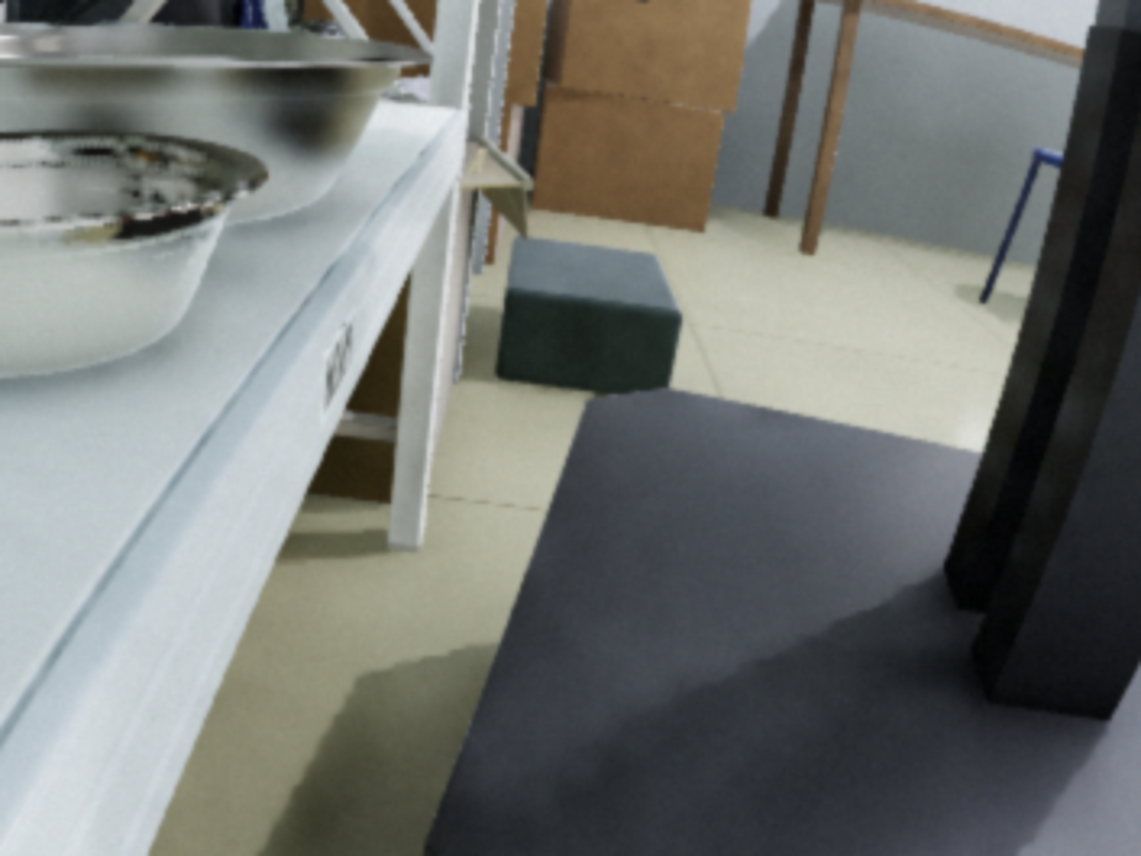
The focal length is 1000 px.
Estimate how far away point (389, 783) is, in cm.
71.2
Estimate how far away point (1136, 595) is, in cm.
42.6
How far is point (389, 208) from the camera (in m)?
0.427
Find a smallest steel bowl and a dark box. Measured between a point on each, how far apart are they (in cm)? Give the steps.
Smallest steel bowl: pixel (46, 211), depth ≈ 29.8 cm
Dark box: pixel (625, 311), depth ≈ 139.9 cm
Difference in the image plane ≈ 38.1 cm
Depth difference = 139.9 - 29.8 = 110.1 cm
Total distance = √(difference in the image plane² + depth difference²) = √(38.1² + 110.1²) = 116.5 cm
